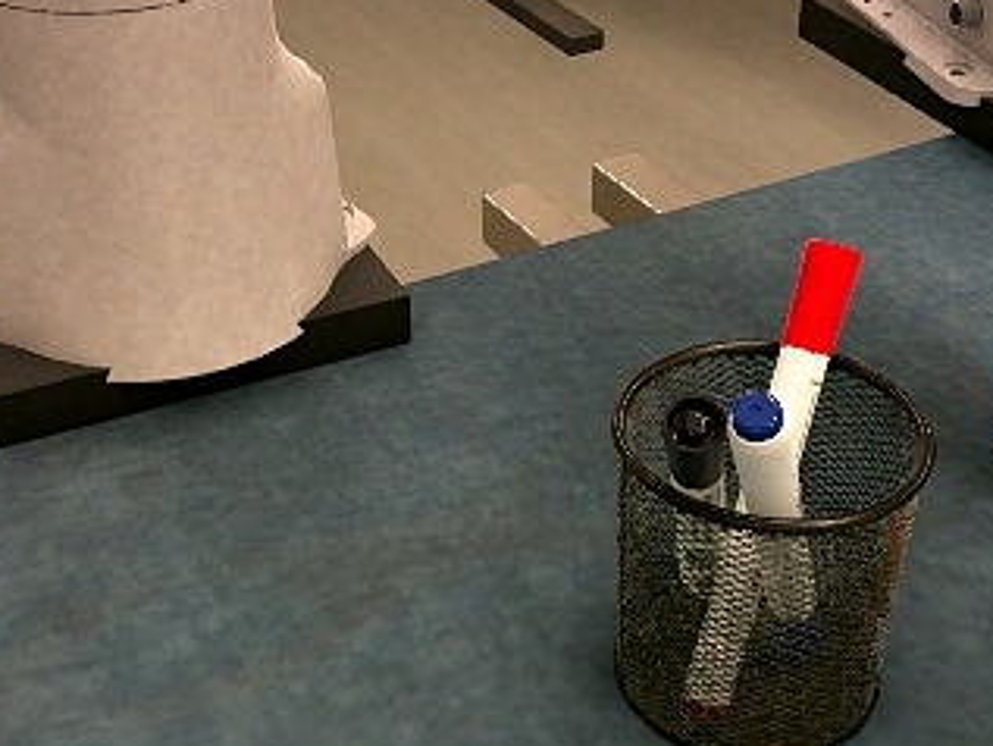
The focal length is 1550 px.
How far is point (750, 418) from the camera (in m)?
0.369
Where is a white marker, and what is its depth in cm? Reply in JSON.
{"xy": [756, 427], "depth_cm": 36.7}
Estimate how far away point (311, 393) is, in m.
0.615
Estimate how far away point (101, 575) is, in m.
0.528
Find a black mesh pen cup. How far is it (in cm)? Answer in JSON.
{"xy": [794, 731], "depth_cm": 46.6}
